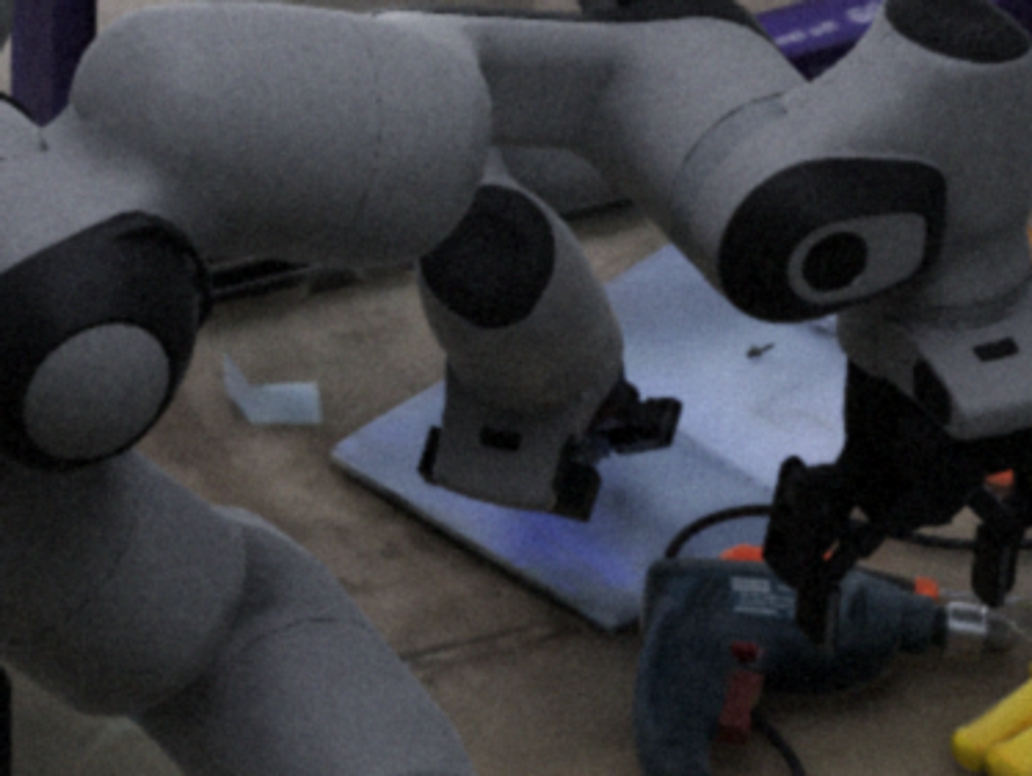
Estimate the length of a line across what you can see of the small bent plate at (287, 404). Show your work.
True span ≈ 5.8 cm
Endpoints: (223, 381), (322, 417)
Span in pixels = √((322 - 223)² + (417 - 381)²) = 105 px
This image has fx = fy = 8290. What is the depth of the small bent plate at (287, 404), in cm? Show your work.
Depth = focal length × true span / span in pixels = 8290 × 5.8 / 105 = 457.9 cm
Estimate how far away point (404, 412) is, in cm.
454.8
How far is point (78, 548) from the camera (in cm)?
359.0
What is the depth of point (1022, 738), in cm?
434.8
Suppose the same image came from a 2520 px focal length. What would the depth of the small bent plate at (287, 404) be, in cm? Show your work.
Depth = focal length × true span / span in pixels = 2520 × 5.8 / 105 = 139.2 cm
